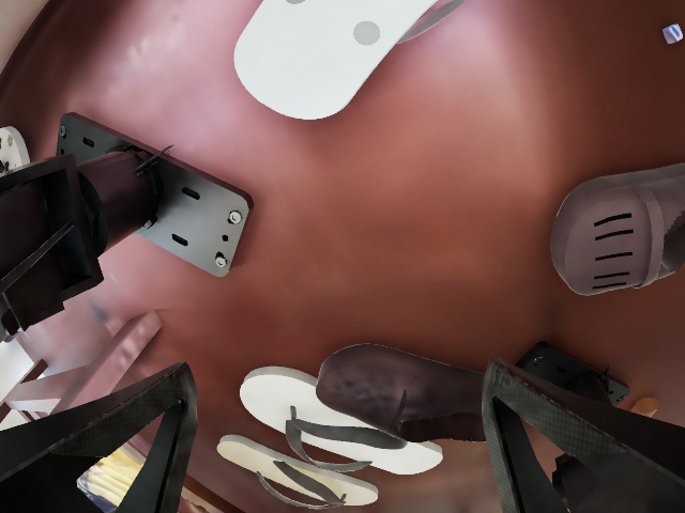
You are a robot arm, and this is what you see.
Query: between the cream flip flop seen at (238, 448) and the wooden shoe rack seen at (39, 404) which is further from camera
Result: the cream flip flop
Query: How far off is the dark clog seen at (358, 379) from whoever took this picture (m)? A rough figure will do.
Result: about 0.24 metres
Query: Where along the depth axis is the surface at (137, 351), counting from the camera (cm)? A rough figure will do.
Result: about 24 centimetres
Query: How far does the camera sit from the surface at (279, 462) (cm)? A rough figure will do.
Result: about 36 centimetres
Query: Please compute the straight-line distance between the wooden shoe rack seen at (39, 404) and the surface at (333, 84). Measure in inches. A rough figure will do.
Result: about 17 inches
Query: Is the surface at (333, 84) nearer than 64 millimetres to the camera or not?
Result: no
